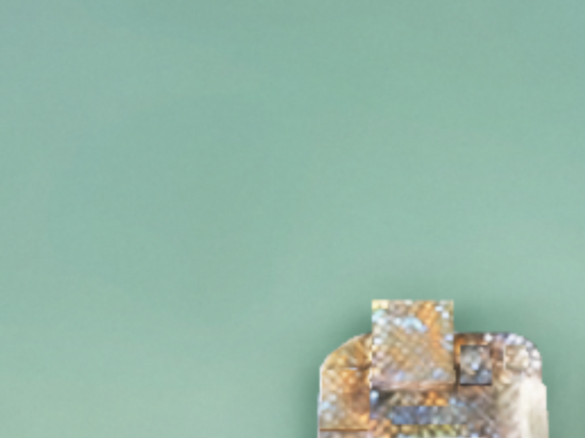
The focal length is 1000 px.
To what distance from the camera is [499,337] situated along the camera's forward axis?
179mm

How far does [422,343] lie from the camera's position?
174 millimetres

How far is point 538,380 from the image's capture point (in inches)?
6.88

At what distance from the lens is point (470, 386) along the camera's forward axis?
176mm

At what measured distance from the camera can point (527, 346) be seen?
17.8 cm

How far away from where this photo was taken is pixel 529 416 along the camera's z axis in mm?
168

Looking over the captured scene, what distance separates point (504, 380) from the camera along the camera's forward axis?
0.176 m

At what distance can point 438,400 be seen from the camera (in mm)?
175

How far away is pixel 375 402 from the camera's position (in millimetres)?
177
